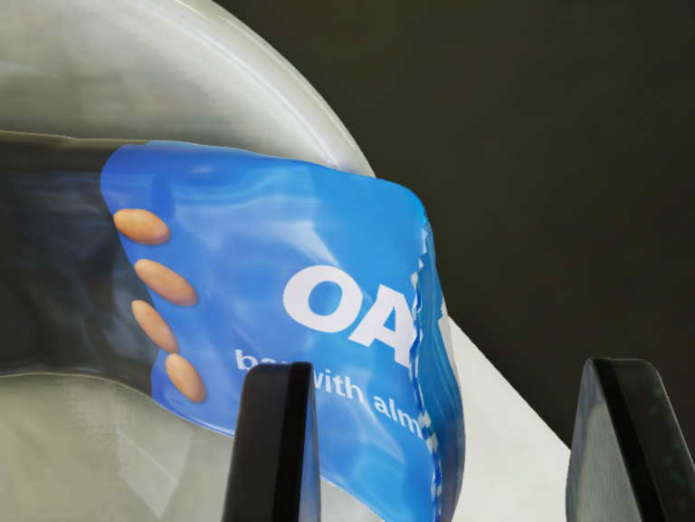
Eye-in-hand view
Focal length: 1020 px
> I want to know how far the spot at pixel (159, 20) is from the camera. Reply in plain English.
The spot at pixel (159, 20) is at a depth of 11 cm.
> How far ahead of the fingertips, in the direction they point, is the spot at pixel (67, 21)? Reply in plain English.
The approach-axis offset between the TCP and the spot at pixel (67, 21) is 4 cm.
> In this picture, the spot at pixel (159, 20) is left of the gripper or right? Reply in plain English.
Relative to the gripper, the spot at pixel (159, 20) is on the left.
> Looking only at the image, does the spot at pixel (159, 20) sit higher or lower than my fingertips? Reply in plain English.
In the image, the spot at pixel (159, 20) appears higher than the fingertips.
